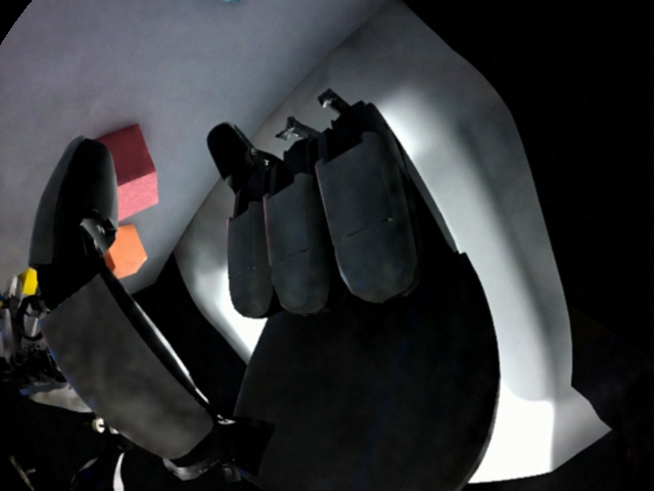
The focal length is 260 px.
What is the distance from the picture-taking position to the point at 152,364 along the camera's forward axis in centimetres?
4.7

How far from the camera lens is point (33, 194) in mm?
132

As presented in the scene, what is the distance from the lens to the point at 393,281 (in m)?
0.040

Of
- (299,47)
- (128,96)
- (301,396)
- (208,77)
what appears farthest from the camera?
(299,47)

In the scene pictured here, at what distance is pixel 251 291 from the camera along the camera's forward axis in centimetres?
6.3

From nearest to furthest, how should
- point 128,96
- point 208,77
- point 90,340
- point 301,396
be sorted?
point 90,340 → point 301,396 → point 128,96 → point 208,77

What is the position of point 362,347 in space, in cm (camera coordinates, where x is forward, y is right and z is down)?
(6.8, 1.0, 2.8)

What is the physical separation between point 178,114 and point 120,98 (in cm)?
7.0

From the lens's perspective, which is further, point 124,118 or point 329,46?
point 329,46

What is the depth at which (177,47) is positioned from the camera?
13.5cm

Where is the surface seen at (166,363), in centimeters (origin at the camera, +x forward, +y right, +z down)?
(5.0, -3.8, 2.8)

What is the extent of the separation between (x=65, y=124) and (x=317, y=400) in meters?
0.245

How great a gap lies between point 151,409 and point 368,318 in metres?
0.063

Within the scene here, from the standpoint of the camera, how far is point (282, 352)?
8.5 centimetres

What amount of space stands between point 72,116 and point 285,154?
0.644 feet

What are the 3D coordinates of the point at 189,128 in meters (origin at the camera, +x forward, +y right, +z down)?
(0.239, -0.148, -0.126)

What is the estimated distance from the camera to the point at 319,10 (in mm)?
172

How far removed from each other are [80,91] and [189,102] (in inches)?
4.37

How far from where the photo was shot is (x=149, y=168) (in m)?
0.176

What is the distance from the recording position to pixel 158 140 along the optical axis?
222 millimetres

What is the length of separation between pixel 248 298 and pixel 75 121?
0.704 feet

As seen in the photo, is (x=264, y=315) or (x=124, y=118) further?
(x=124, y=118)

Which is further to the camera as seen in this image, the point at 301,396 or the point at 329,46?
the point at 329,46
